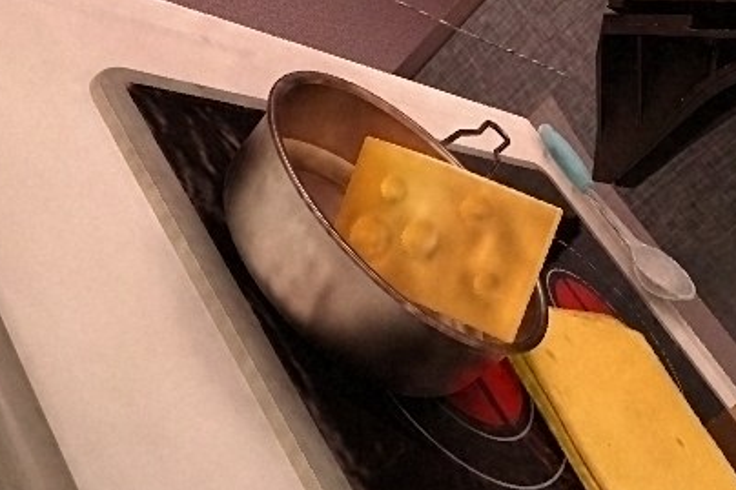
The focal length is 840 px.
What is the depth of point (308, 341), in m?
0.198
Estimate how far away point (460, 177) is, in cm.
21.0
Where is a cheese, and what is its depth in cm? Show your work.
Position in the image: (403, 232)
Edges: (344, 199), (537, 276)
Size in the image = sqrt((537 - 344)^2 + (276 - 199)^2) = 208 px
Physical size: about 5.5 cm
Distance from the camera = focal length * physical size / size in the image = 840 * 5.5 / 208 = 22.2 cm
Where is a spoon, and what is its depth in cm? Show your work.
Position in the image: (676, 285)
Edges: (542, 145), (684, 300)
Size in the image = sqrt((684 - 542)^2 + (300 - 145)^2) = 210 px
Physical size: about 12.1 cm
Distance from the camera = focal length * physical size / size in the image = 840 * 12.1 / 210 = 48.4 cm
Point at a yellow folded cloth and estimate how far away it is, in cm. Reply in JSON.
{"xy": [625, 421], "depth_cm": 28.5}
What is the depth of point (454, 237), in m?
0.211
